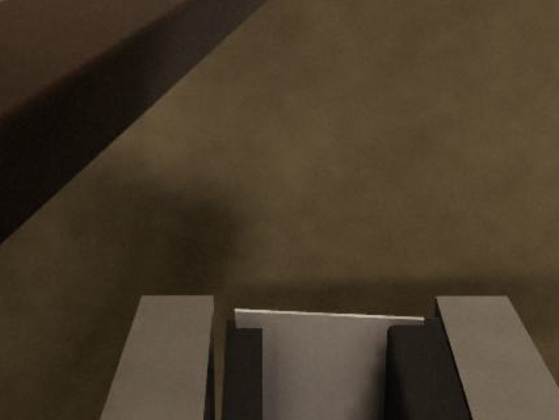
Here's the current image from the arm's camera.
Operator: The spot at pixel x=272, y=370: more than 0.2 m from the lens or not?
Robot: No
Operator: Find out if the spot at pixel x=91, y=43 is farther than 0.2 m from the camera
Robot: Yes
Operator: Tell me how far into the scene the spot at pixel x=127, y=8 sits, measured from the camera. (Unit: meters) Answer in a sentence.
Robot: It's 0.41 m away.
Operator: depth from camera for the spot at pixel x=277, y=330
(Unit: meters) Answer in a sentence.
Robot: I'd say 0.07 m.
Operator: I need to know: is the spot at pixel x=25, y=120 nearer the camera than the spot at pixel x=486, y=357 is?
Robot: No
